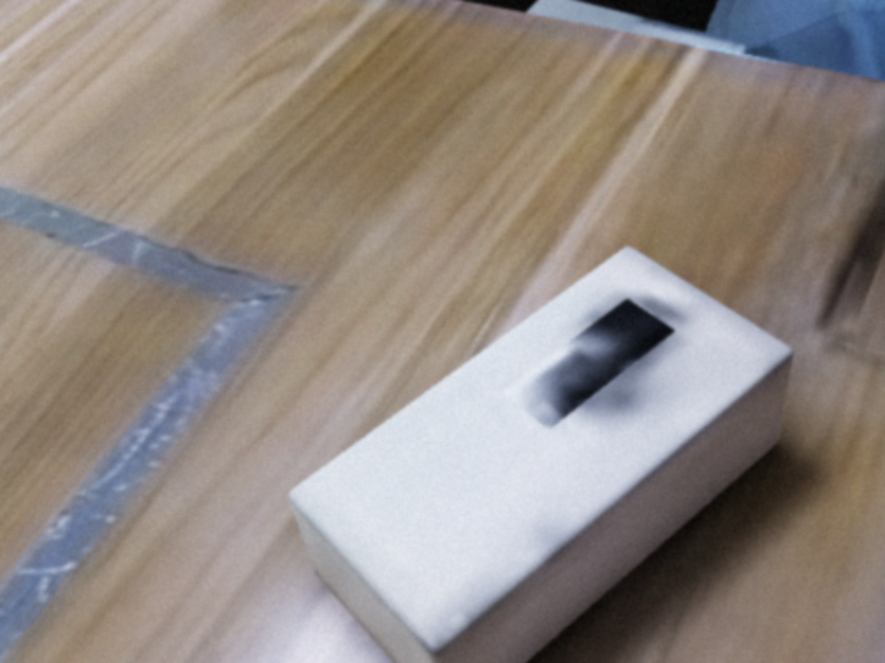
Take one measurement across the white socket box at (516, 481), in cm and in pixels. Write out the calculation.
True size: about 14.6 cm
Edge pixels: (357, 621), (721, 304)
Apparent size = sqrt((721 - 357)^2 + (621 - 304)^2) = 483 px
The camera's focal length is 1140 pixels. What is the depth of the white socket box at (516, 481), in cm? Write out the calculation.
Depth = focal length * true size / apparent size = 1140 * 14.6 / 483 = 34.5 cm
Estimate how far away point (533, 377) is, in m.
0.344
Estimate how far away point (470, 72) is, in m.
0.540
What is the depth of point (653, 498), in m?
0.325
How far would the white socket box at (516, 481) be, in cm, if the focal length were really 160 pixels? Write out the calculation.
Depth = focal length * true size / apparent size = 160 * 14.6 / 483 = 4.8 cm
